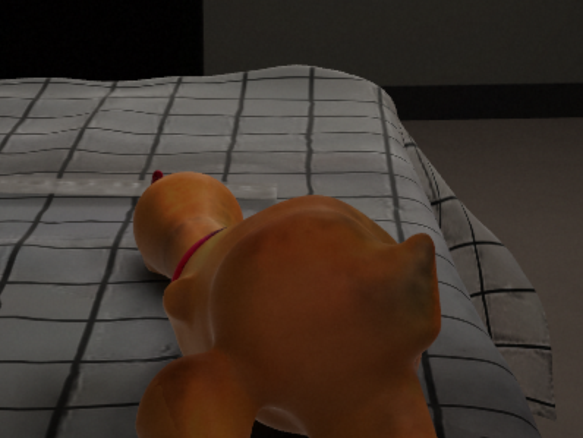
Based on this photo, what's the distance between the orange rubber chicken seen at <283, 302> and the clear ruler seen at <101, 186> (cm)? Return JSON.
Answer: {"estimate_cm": 36.0}
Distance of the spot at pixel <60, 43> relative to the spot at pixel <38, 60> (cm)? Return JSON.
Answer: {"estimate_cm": 2.5}
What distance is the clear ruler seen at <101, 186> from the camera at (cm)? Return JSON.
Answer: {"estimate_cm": 90.4}
